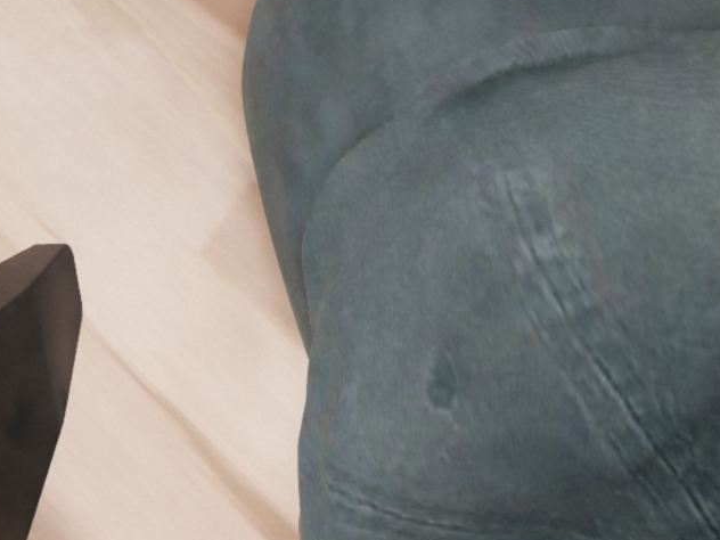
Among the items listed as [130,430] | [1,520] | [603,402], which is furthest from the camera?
[130,430]

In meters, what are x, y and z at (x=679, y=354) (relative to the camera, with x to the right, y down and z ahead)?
(0.055, 0.015, 0.162)

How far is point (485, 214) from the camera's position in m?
0.189

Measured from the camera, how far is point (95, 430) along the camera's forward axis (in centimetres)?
31.8

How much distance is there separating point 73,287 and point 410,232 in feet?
0.370

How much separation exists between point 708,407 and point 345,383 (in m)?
0.074

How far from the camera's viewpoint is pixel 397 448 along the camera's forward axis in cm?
18.7

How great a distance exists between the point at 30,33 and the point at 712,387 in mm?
285

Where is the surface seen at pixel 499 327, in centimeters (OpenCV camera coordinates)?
(2.7, 1.1, 17.8)

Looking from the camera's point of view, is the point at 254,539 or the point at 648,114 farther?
the point at 254,539

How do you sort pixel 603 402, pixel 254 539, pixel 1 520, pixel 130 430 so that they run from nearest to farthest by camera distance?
pixel 1 520
pixel 603 402
pixel 254 539
pixel 130 430

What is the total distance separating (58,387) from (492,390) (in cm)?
9.9

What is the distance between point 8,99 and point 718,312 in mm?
280

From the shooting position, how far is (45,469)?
3.76 inches

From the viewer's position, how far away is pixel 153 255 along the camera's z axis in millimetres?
317

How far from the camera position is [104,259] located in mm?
324

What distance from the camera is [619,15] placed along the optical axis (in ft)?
0.755

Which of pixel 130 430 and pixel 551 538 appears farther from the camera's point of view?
pixel 130 430

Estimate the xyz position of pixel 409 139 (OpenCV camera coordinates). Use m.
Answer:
(0.012, -0.033, 0.235)

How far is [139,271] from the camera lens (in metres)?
0.319

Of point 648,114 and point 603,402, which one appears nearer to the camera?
point 603,402

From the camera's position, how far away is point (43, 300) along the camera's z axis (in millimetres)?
95

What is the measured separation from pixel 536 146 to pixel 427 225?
2.9 centimetres
